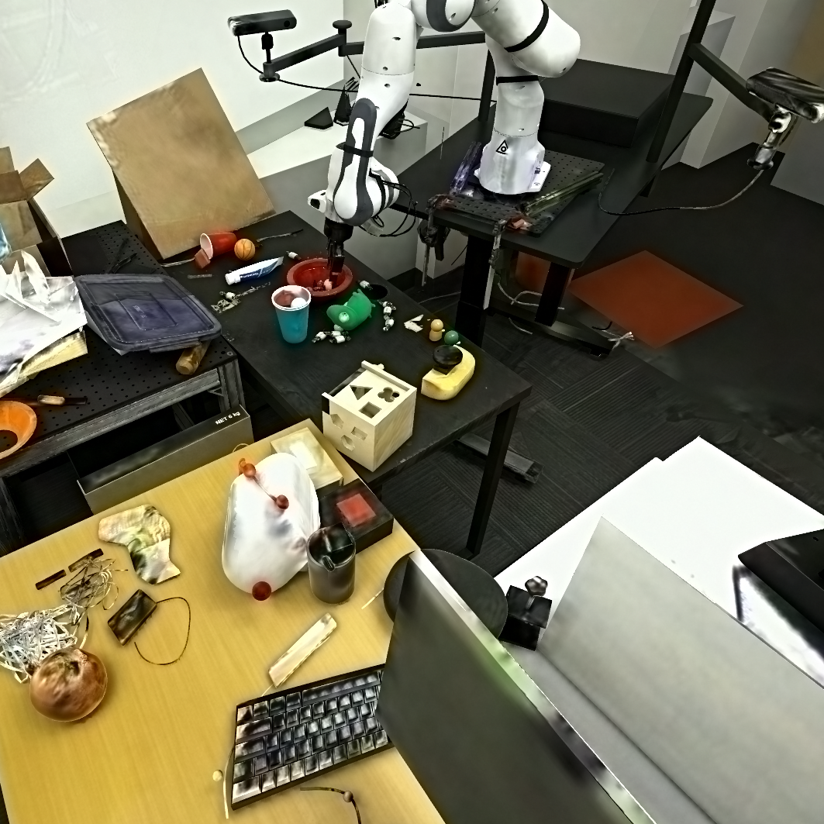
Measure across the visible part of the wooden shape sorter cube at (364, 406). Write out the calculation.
Actual size ≈ 19.0 cm
Edge pixels: (341, 382), (401, 445)
Size in pixels = √((401 - 341)² + (445 - 382)²) = 87 px
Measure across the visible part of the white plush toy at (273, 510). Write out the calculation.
Actual size ≈ 24.6 cm
Edge pixels: (263, 600), (281, 452)
Size in pixels = √((281 - 263)² + (600 - 452)²) = 149 px
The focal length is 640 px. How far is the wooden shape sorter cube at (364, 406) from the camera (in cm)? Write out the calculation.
Distance from the camera = focal length × actual size / size in pixels = 640 × 19.0 / 87 = 139.8 cm
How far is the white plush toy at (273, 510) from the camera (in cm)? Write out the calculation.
Distance from the camera = focal length × actual size / size in pixels = 640 × 24.6 / 149 = 105.7 cm
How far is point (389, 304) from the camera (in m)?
1.72
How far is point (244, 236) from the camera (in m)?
2.01
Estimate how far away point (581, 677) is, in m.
1.10
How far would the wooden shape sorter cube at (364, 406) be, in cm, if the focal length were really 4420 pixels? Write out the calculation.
Distance from the camera = focal length × actual size / size in pixels = 4420 × 19.0 / 87 = 965.3 cm
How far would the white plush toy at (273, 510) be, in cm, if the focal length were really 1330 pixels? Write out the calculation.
Distance from the camera = focal length × actual size / size in pixels = 1330 × 24.6 / 149 = 219.6 cm
